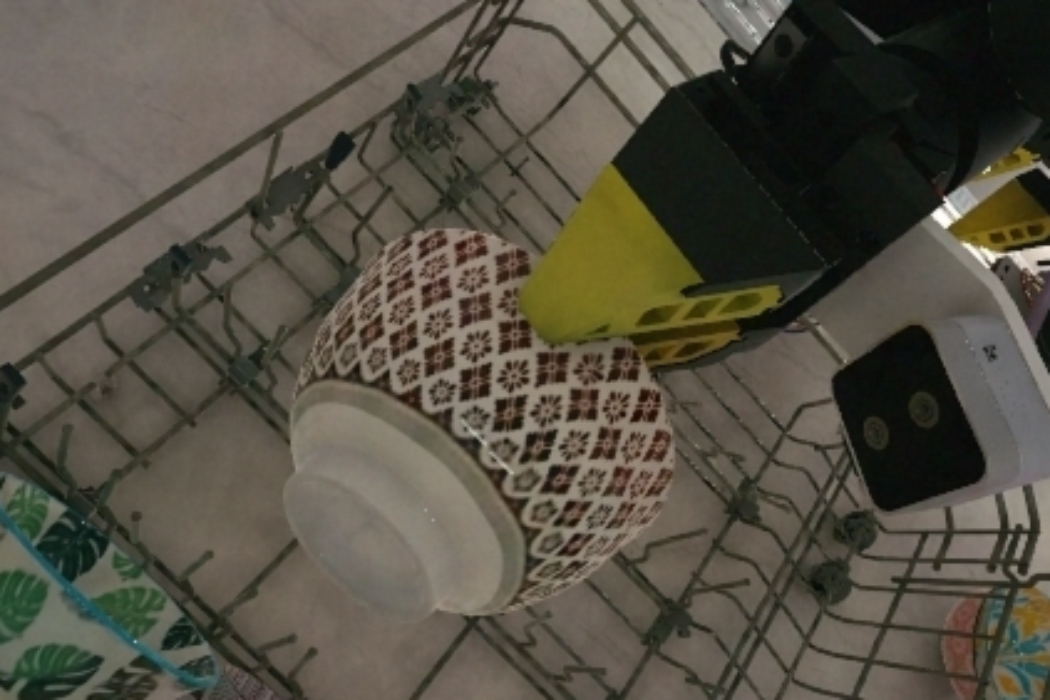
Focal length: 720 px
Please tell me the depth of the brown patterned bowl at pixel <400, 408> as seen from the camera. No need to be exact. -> 16 centimetres.
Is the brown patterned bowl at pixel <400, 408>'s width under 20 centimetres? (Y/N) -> Y.
